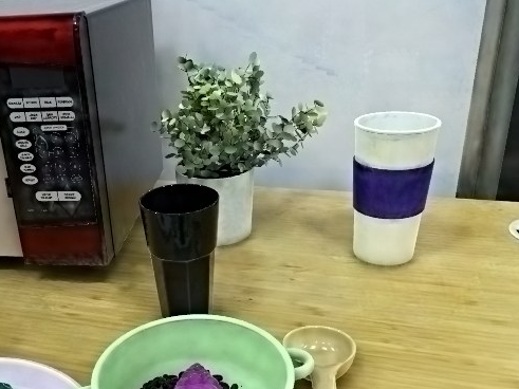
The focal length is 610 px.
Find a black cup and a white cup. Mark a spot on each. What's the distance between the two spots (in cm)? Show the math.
Black cup: at (190, 254), depth ≈ 57.3 cm
White cup: at (391, 141), depth ≈ 63.0 cm
Offset across the image ≈ 23.7 cm
Depth offset = 63.0 - 57.3 = 5.7 cm
Straight-line distance = √(offset across the image² + depth offset²) = √(23.7² + 5.7²) = 24.4 cm
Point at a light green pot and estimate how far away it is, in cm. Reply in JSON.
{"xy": [166, 343], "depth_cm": 54.1}
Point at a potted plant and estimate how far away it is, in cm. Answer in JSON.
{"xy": [236, 176], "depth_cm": 73.4}
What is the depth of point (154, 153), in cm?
92.3
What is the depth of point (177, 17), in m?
0.93
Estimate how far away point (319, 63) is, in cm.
89.9
